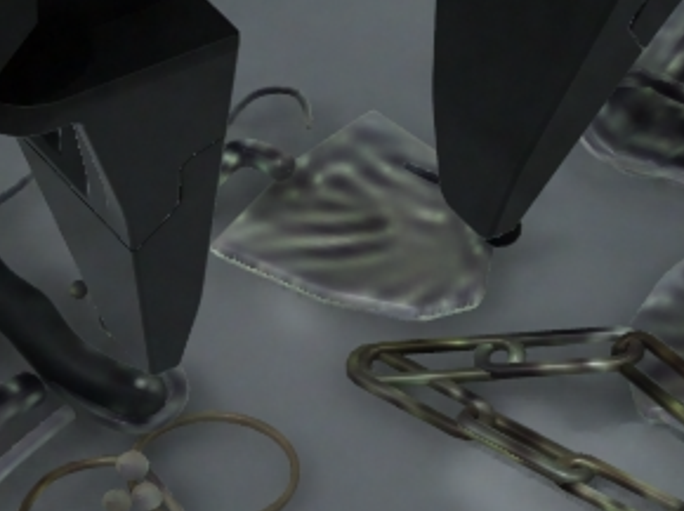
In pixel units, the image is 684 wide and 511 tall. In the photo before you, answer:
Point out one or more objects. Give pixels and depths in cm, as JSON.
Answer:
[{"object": "beaded hoop", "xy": [119, 505], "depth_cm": 68.4}, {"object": "dark hair clip", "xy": [81, 363], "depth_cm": 69.8}]

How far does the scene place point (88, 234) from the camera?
614mm

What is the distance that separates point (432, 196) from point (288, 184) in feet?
0.07

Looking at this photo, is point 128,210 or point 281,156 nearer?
point 128,210

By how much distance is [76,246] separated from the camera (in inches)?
24.54

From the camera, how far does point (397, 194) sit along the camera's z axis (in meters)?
0.73

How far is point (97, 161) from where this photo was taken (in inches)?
22.67

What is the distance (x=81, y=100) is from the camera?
561mm

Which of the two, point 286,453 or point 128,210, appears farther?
point 286,453

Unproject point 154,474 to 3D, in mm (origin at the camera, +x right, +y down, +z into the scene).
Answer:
(-24, 28, 689)

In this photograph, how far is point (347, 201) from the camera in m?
0.73

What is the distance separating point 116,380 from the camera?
0.70 meters

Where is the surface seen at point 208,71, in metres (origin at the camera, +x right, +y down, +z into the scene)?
(-0.014, -0.020, 0.571)

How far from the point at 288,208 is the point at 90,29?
0.17m

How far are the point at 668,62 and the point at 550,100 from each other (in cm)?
11.2

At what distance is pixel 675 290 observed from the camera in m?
0.72

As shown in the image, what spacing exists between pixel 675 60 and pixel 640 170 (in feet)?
0.05
